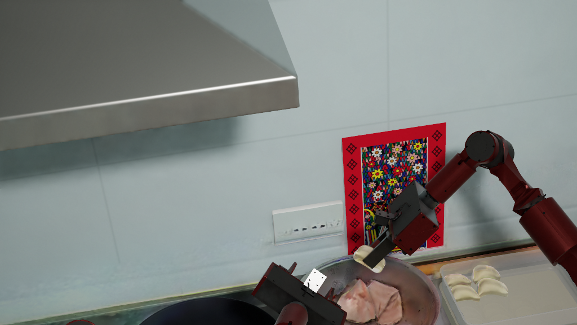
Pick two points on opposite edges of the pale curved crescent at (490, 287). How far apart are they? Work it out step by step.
True span ~ 6.3 cm
Opposite edges: (476, 288), (507, 287)
Span in the image = sqrt((507 - 476)**2 + (288 - 287)**2) = 31 px
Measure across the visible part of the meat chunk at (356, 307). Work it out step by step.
True span ~ 7.8 cm
Opposite edges: (349, 289), (362, 323)
Span in the image = sqrt((362 - 349)**2 + (323 - 289)**2) = 36 px
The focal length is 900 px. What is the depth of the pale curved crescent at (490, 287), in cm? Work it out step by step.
Distance from the camera = focal length * true span / span in the image = 900 * 6.3 / 31 = 182.9 cm
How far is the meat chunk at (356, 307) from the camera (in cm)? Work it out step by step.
Distance from the camera = focal length * true span / span in the image = 900 * 7.8 / 36 = 195.0 cm
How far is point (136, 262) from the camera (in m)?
1.953
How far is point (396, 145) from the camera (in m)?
1.899
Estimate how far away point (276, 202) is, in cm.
193.4
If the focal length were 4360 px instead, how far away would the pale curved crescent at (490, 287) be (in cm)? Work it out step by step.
Distance from the camera = focal length * true span / span in the image = 4360 * 6.3 / 31 = 886.1 cm
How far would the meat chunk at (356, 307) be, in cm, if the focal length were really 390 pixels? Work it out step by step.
Distance from the camera = focal length * true span / span in the image = 390 * 7.8 / 36 = 84.5 cm
